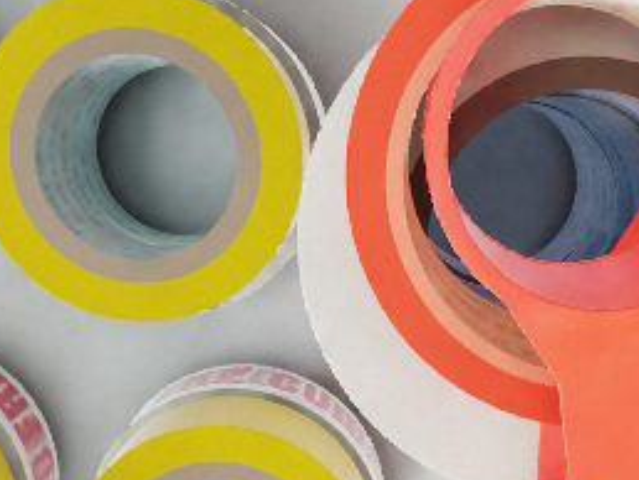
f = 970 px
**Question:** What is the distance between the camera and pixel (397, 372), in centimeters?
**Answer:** 25.8 cm.

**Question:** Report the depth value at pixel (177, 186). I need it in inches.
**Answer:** 18.5 in.

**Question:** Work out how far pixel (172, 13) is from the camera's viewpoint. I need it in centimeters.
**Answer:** 37.4 cm.

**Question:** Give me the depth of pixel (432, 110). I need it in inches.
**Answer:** 7.6 in.

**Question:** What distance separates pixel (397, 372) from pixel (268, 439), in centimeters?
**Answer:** 14.9 cm.

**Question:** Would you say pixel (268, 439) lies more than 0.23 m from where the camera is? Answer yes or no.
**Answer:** Yes.

